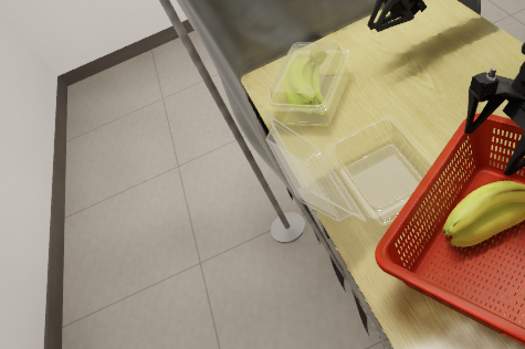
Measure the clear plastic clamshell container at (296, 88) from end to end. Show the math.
Real span ≈ 20.3 cm
Edges: (291, 124), (325, 42)
Apparent span = √((325 − 291)² + (124 − 42)²) = 89 px
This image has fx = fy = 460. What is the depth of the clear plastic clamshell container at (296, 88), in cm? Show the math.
Distance = focal length × real span ÷ apparent span = 460 × 20.3 ÷ 89 = 104.9 cm
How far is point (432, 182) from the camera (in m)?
0.727
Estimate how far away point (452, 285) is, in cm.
72.2
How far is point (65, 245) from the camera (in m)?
2.063
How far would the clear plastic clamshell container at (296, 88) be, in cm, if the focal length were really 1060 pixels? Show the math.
Distance = focal length × real span ÷ apparent span = 1060 × 20.3 ÷ 89 = 241.8 cm
